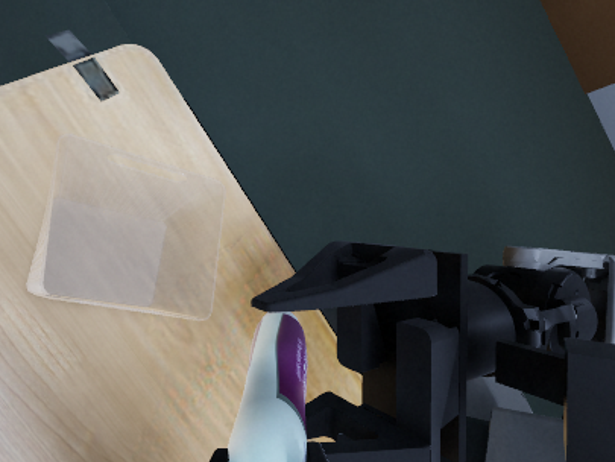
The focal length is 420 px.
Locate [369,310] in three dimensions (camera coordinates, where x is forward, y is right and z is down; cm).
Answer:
(23.7, 3.3, 4.3)

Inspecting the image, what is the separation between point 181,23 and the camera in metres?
1.10

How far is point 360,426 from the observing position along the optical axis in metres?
0.21

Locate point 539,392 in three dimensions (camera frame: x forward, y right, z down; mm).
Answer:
(198, 102, 71)

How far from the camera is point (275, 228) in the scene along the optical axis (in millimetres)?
1178

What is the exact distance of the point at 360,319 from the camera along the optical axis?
233 mm

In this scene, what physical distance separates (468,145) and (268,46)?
1.04m

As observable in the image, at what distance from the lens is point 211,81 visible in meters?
1.13

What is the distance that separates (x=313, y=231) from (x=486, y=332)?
1031 millimetres

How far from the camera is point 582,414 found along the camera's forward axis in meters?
0.16

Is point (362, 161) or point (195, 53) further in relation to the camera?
point (362, 161)

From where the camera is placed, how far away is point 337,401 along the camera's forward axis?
0.778 ft

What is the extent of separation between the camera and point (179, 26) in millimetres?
1093

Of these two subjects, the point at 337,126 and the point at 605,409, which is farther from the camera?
the point at 337,126

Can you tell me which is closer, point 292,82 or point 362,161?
point 292,82

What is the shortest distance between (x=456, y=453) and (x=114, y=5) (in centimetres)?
117.0

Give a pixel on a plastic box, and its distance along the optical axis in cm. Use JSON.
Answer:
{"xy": [161, 257], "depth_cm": 36.3}

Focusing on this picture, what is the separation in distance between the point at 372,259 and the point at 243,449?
0.13 meters
